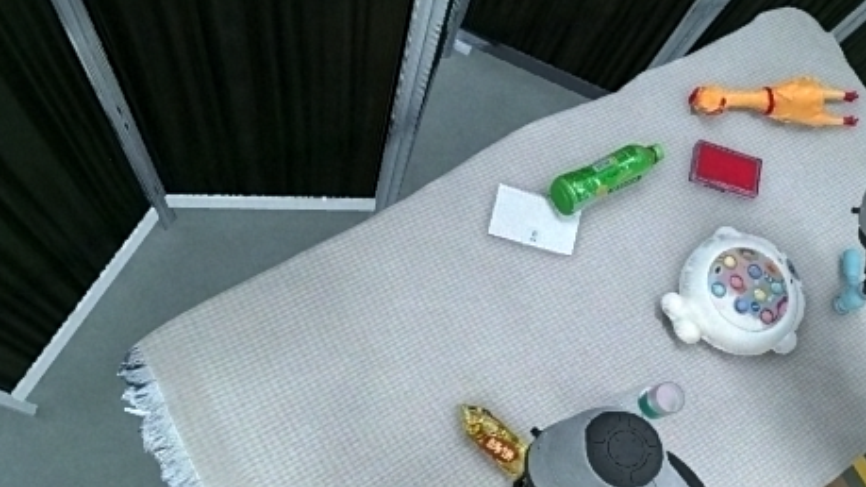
Prompt: Depth reading at the red ink pad case at (736,176) (centimetres)? A rough figure will do. Tell me briefly.
Response: About 135 cm from the camera.

Prompt: I'm curious how wide the green drink bottle at (574,187) is. [centimetres] A rough figure will do. Tell me briefly.
Response: Somewhere near 6 cm.

Prompt: From the camera, how far is the flat white box at (525,210) (centimetres)? A rough figure will do. Tell me briefly.
Response: About 127 cm.

Prompt: Quick one: depth of the blue toy hammer at (853,255) (centimetres)? A rough figure will do. Answer in a sentence.
Response: I'd estimate 134 cm.

